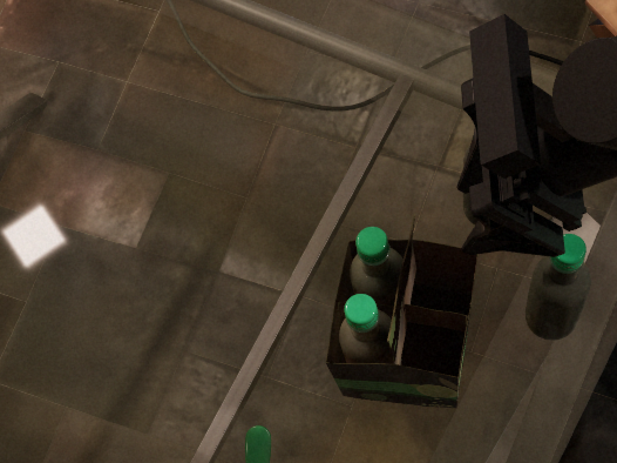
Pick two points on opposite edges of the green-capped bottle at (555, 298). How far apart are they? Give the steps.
Physical span ~ 4.9 cm
Endpoints: (527, 292), (584, 304)
Span in pixels = sqrt((584 - 527)**2 + (304 - 292)**2) = 58 px
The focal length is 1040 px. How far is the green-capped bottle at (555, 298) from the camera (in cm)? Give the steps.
Distance = focal length * physical span / span in pixels = 1040 * 4.9 / 58 = 87.9 cm
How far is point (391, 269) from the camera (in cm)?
86.7
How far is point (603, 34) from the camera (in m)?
1.13
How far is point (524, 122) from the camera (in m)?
0.60
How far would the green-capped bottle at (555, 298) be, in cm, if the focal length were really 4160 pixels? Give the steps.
Distance = focal length * physical span / span in pixels = 4160 * 4.9 / 58 = 351.4 cm
